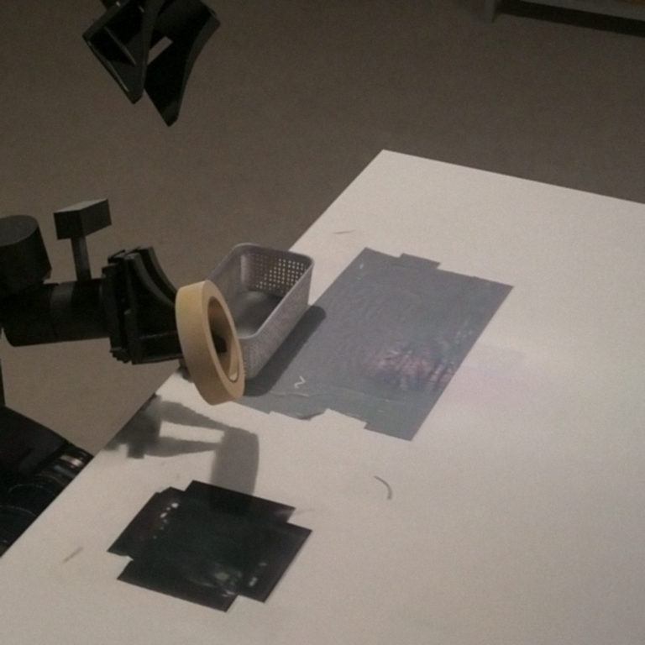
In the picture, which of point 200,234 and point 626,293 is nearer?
point 626,293

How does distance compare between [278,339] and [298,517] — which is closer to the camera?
[298,517]

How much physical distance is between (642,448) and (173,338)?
45.7 centimetres

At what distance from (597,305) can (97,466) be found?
1.959ft

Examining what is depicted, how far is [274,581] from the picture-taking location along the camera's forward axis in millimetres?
1172

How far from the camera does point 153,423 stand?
1.353 metres

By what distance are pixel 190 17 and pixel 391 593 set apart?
2.004 feet

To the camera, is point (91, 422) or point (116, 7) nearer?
point (116, 7)

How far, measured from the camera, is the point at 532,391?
4.653 feet

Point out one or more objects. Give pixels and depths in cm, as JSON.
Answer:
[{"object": "small grey container", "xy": [256, 306], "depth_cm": 153.3}, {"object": "beige tape", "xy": [228, 368], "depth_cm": 129.2}]

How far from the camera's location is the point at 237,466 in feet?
4.270

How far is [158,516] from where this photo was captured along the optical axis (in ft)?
4.060

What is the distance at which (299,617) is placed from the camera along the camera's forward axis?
1.138 m

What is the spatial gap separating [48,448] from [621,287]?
68.6 cm

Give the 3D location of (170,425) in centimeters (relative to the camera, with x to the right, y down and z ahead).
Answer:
(-14.5, 9.9, 135.2)

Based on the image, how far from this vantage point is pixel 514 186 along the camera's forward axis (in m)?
1.806

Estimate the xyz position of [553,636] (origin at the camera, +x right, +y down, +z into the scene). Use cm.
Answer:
(18.5, 25.1, 112.9)

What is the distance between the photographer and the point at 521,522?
1.246 m
